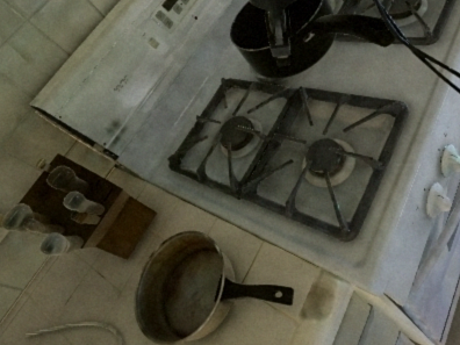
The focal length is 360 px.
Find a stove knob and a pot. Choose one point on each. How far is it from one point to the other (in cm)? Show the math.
Stove knob: at (450, 167), depth ≈ 60.5 cm
Pot: at (174, 287), depth ≈ 61.2 cm
Offset across the image ≈ 50.8 cm
Depth offset = 61.2 - 60.5 = 0.7 cm
Straight-line distance = √(offset across the image² + depth offset²) = √(50.8² + 0.7²) = 50.8 cm
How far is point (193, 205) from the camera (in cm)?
71.3
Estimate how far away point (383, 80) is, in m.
0.68
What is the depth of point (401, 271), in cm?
53.7
